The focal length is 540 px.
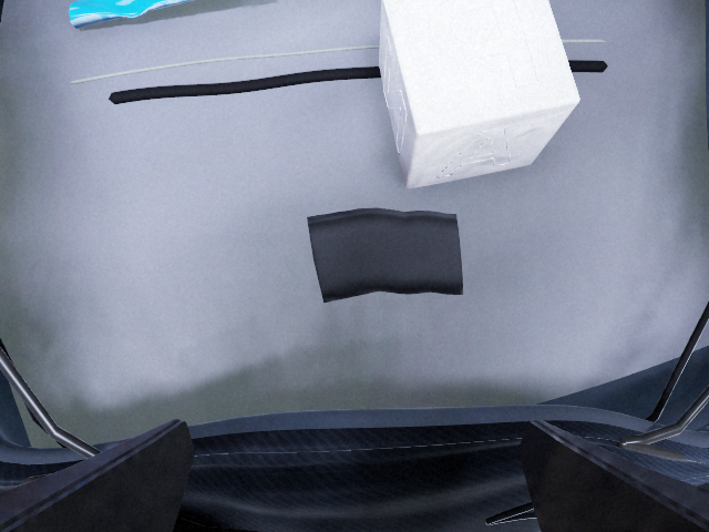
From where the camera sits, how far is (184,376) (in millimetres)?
191

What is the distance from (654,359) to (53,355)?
0.218 metres

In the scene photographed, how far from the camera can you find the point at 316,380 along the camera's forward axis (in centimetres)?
20.1

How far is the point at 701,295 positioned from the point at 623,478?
165 millimetres

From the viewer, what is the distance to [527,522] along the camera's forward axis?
0.185 metres

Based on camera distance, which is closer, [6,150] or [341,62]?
[6,150]

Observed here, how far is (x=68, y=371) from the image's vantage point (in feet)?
0.601

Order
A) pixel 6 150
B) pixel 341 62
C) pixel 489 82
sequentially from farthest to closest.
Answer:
pixel 341 62
pixel 6 150
pixel 489 82

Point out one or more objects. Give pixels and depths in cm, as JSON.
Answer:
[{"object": "white block", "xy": [487, 90], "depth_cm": 16.9}]

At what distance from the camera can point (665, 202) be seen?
216mm

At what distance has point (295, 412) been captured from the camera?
145mm

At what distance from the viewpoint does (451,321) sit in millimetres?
212

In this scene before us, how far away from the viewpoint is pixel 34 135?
0.636ft

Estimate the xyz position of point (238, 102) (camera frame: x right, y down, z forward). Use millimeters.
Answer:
(-45, -63, 211)

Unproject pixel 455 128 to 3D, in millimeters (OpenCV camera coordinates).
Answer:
(31, -43, 168)

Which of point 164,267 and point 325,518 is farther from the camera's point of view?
point 164,267

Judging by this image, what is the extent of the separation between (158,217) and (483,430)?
133mm

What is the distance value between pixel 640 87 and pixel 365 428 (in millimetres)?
177
